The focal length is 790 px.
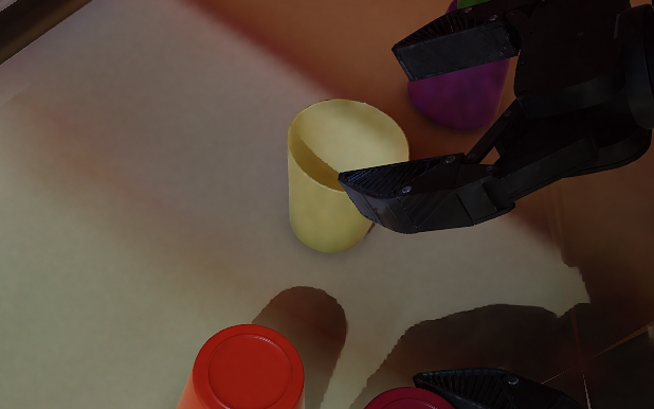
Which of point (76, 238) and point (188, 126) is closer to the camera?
point (76, 238)

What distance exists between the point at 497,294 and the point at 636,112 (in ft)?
0.671

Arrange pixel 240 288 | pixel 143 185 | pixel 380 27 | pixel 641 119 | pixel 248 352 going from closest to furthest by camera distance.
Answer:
1. pixel 641 119
2. pixel 248 352
3. pixel 240 288
4. pixel 143 185
5. pixel 380 27

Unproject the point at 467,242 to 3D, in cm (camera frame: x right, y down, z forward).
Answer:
(9.7, 2.6, 54.5)

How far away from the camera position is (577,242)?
56.1cm

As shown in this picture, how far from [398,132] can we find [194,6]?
0.247m

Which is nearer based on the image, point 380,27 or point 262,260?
point 262,260

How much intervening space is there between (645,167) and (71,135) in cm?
43.3

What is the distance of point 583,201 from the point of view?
58.5 cm

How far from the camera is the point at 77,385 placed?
0.443 meters

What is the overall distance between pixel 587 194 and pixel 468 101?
0.114 meters

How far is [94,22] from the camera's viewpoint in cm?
61.5

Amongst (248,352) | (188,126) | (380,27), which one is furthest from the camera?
(380,27)

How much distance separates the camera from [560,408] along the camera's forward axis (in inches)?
12.94

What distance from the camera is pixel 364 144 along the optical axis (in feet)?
1.689

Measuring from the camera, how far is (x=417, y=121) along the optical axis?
1.991 ft

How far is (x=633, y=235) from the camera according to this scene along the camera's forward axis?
573mm

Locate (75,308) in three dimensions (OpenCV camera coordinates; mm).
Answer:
(-150, 62, 470)

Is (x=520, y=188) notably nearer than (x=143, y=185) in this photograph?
Yes

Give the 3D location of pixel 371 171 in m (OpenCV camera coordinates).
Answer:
(0.022, -0.017, 0.392)

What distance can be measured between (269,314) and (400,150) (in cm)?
13.0

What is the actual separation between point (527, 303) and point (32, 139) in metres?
0.353

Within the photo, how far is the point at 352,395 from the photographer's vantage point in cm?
46.5
